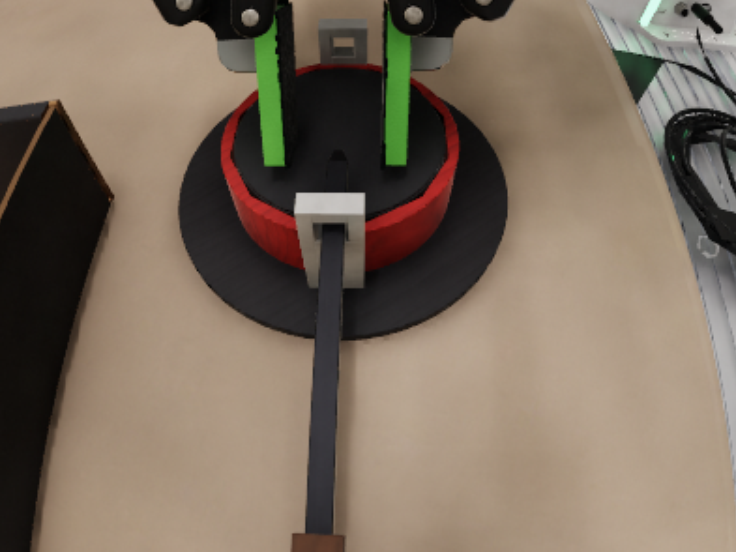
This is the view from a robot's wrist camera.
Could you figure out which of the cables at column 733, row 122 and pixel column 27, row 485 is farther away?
the cables at column 733, row 122
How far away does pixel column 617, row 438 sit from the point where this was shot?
roughly 14.5 centimeters
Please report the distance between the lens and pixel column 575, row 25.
roughly 25.1 centimeters
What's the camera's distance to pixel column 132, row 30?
roughly 24.8 centimeters
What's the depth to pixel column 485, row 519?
roughly 13.5 centimeters
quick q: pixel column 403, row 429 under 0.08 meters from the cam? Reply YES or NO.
NO
